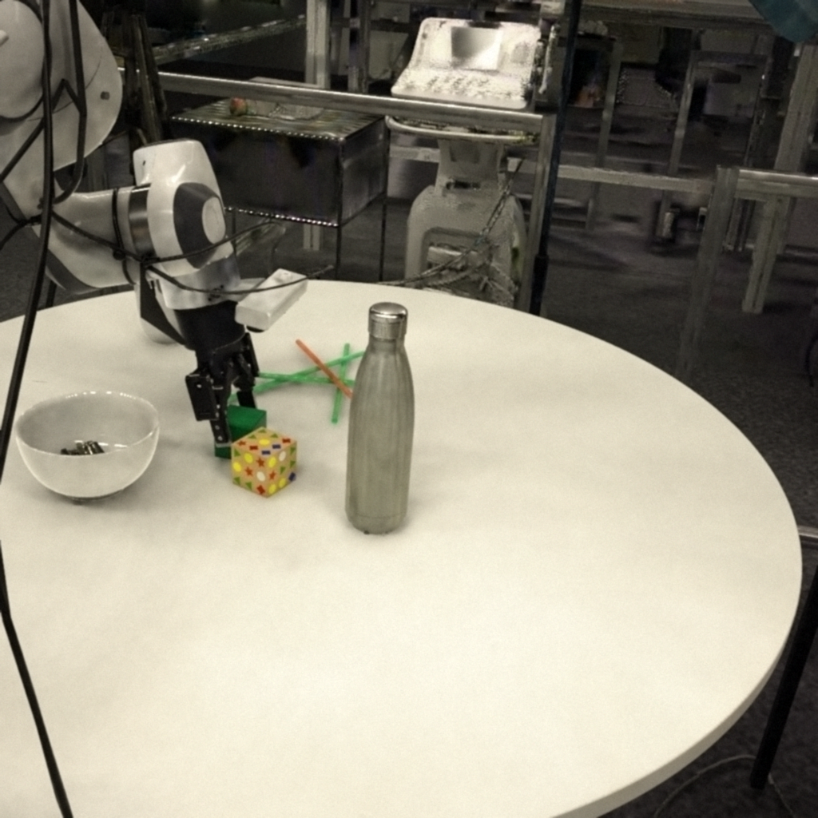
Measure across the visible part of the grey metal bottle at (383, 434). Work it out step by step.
Actual size ≈ 6.9 cm
Edges: (348, 432), (413, 436)
Size in the image = √((413 - 348)² + (436 - 432)²) = 65 px
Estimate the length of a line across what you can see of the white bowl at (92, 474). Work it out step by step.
Actual size ≈ 14.0 cm
Edges: (18, 445), (155, 445)
Size in the image = 155 - 18 = 137 px
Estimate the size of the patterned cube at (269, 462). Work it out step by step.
Actual size ≈ 7.5 cm
Edges: (231, 462), (296, 462)
Size in the image = 296 - 231 = 65 px
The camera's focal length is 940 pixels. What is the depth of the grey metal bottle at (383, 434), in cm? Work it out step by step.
Distance = focal length × actual size / size in the image = 940 × 6.9 / 65 = 99.8 cm
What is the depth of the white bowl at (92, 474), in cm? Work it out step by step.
Distance = focal length × actual size / size in the image = 940 × 14.0 / 137 = 96.1 cm
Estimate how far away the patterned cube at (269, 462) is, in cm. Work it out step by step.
Distance = focal length × actual size / size in the image = 940 × 7.5 / 65 = 108.5 cm
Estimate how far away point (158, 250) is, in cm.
93.0
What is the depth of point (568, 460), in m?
1.199
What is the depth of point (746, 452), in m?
1.248
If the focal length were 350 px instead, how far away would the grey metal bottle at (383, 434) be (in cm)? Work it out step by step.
Distance = focal length × actual size / size in the image = 350 × 6.9 / 65 = 37.2 cm
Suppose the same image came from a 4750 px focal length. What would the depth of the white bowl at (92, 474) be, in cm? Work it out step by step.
Distance = focal length × actual size / size in the image = 4750 × 14.0 / 137 = 485.4 cm
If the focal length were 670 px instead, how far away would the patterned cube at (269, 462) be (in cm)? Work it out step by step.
Distance = focal length × actual size / size in the image = 670 × 7.5 / 65 = 77.3 cm
